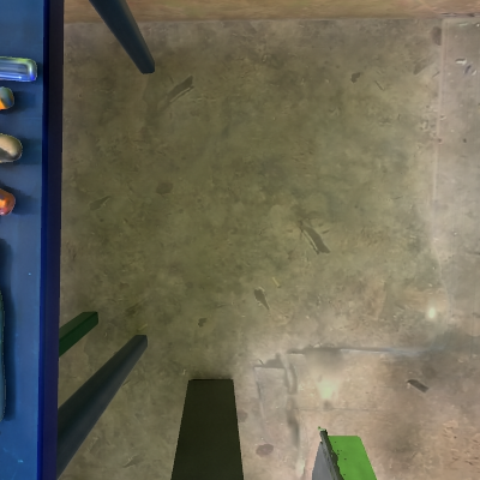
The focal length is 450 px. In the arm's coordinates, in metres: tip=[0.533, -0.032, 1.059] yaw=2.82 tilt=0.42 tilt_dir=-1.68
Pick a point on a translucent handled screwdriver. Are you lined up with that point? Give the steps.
Translucent handled screwdriver: pixel (12, 67)
Going straight down, the gripper lands at: (208, 241)
Gap right in the picture ≈ -0.179 m
Gap up in the picture ≈ 0.203 m
Picture right, in the arm's axes = (cos(yaw), sin(yaw)) = (cos(2.82), sin(2.82)) = (-0.949, 0.316)
Picture up, in the arm's axes = (-sin(yaw), cos(yaw)) = (-0.316, -0.949)
Move = gap right × picture right + gap up × picture up = -0.179 × (-0.949, 0.316) + 0.203 × (-0.316, -0.949) = (0.106, -0.249) m
Target = tip + move = (0.533, -0.032) + (0.106, -0.249) = (0.639, -0.281) m
Length of the move = √(0.106² + (-0.249)²) = 0.271 m
Lined up (within 0.02 m)? 0.271 ≥ 0.02, so no
